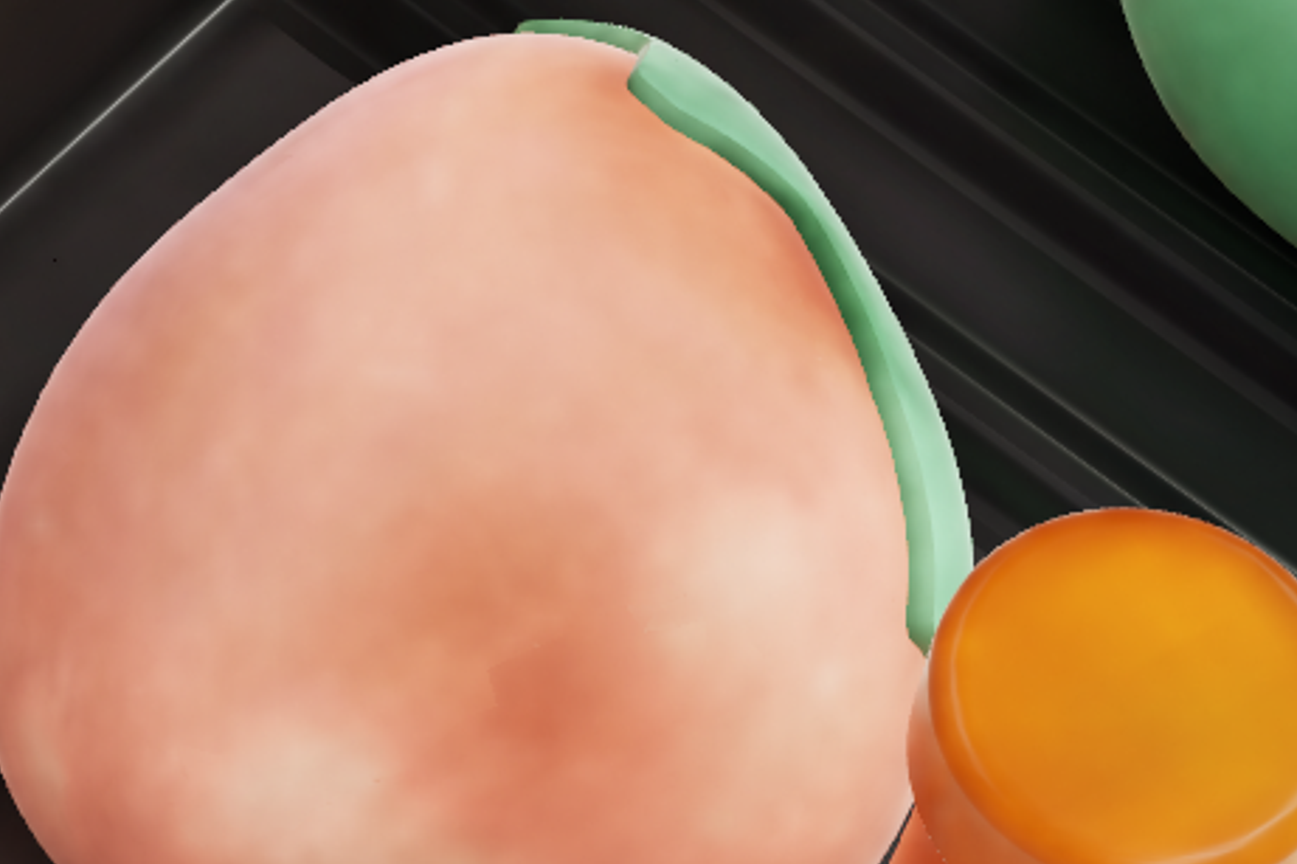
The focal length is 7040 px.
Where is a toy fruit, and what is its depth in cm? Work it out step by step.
Position in the image: (634, 415)
Edges: (53, 863), (888, 306)
Size in pixels = sqrt((888 - 53)**2 + (863 - 306)**2) = 1004 px
Actual size ~ 5.3 cm
Depth = focal length * actual size / size in pixels = 7040 * 5.3 / 1004 = 37.2 cm
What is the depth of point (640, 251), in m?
0.364
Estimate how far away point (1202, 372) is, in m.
0.421
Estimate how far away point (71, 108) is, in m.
0.421
